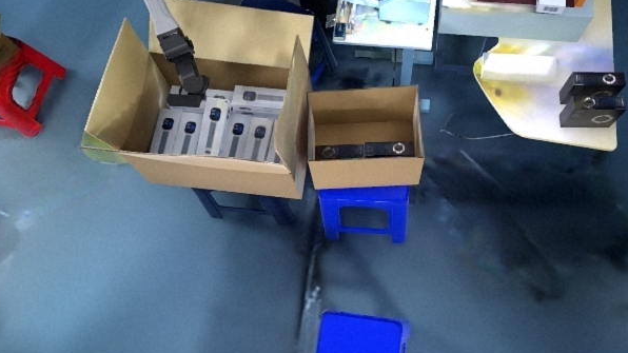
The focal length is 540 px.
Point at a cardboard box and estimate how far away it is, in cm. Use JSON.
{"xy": [351, 106], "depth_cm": 170.4}
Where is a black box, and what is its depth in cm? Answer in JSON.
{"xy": [590, 105], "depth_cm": 157.3}
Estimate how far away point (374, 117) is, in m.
1.785
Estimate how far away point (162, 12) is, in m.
1.449
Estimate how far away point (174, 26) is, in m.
1.459
